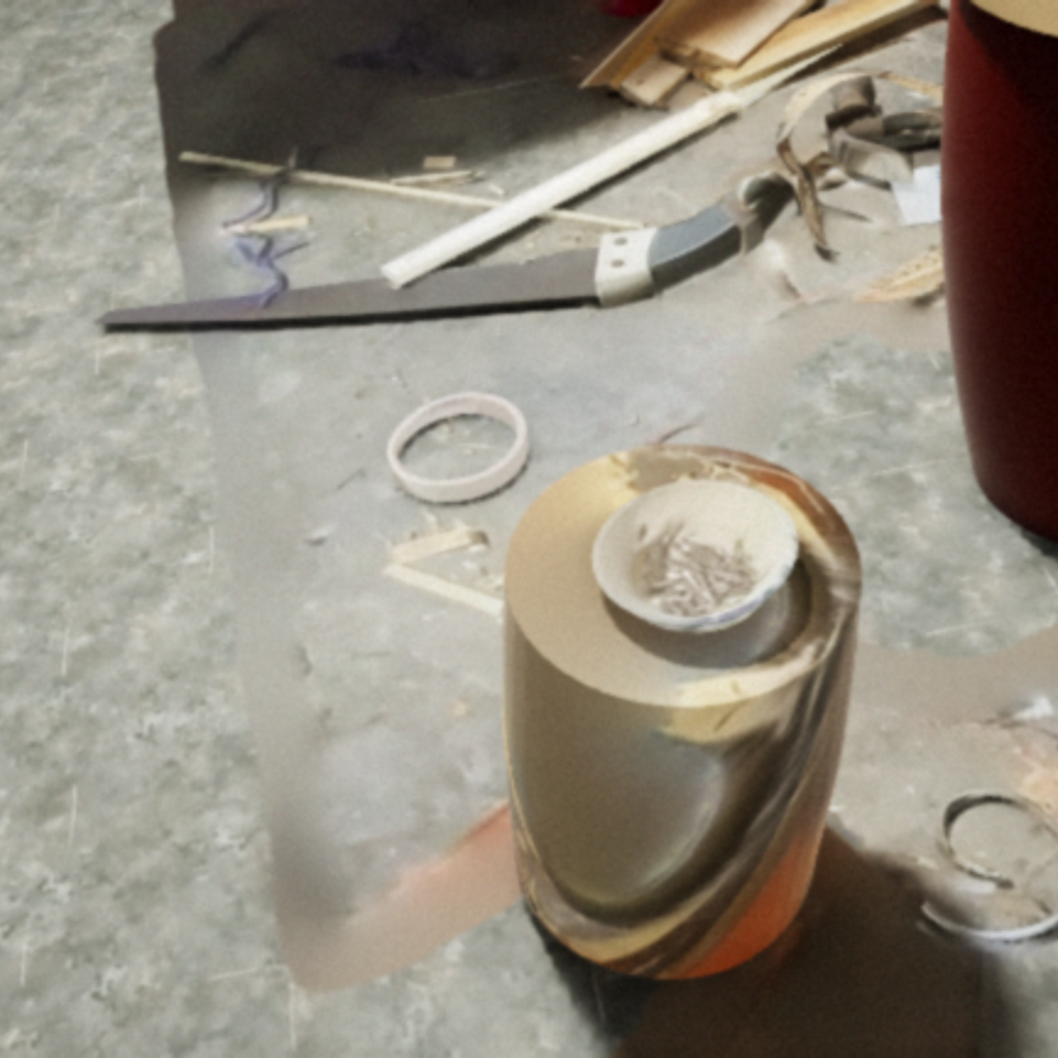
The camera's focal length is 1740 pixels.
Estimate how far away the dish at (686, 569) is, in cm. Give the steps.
Actual size ≈ 8.2 cm
Edge pixels: (593, 555), (795, 555)
Size in the image = 795 - 593 = 202 px
Distance from the camera = focal length * actual size / size in the image = 1740 * 8.2 / 202 = 70.6 cm
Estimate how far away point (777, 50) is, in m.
1.38
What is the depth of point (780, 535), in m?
0.71
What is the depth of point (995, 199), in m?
0.84
